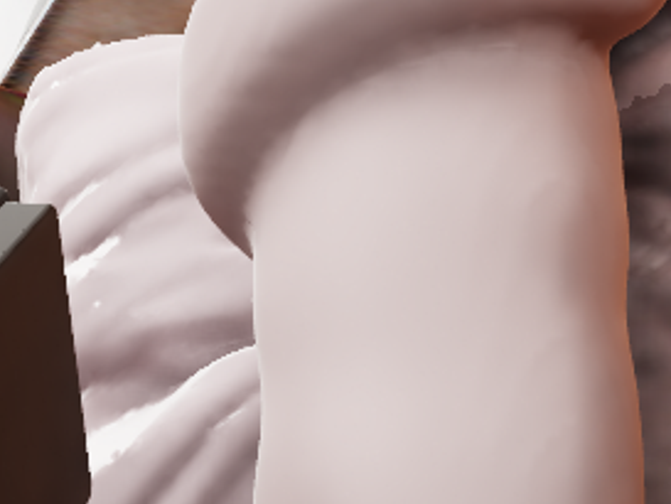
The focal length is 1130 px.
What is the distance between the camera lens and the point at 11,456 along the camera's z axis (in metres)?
0.066

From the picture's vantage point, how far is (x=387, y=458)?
0.076 metres

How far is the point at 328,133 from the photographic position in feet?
0.279

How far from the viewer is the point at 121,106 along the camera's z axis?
140 mm

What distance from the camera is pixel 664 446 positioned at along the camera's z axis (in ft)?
0.359

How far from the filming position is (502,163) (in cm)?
8.0

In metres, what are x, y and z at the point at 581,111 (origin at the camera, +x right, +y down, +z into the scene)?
(0.019, -0.011, 0.085)

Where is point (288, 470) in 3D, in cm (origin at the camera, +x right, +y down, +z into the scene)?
(-0.3, 1.6, 8.2)

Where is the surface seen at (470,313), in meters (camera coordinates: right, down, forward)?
(0.009, 0.004, 0.077)

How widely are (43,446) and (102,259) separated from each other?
2.43 inches

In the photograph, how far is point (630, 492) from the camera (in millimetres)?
79

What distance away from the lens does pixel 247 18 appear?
8.5cm

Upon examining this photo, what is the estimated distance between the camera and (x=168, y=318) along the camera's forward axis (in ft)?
0.402
